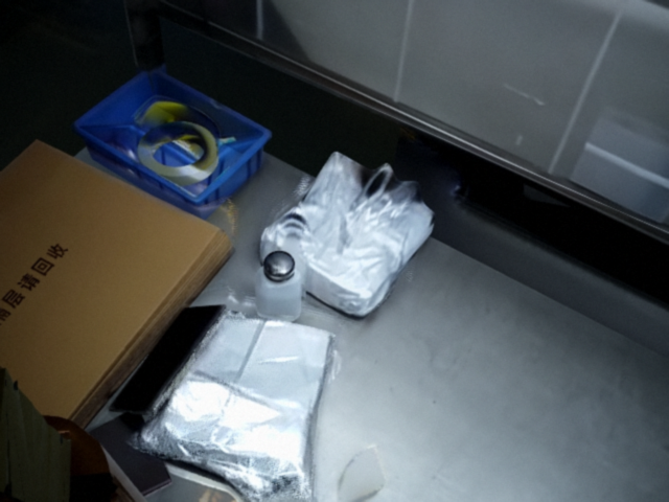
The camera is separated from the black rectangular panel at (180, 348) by 93.7cm.
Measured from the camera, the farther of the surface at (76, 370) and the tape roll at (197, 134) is the tape roll at (197, 134).
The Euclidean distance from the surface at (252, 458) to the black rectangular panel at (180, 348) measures 17.2cm.
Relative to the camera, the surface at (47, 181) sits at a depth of 105.3cm.
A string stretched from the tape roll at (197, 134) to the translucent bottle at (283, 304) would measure 35.9cm.
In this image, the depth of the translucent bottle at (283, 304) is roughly 95.7cm.
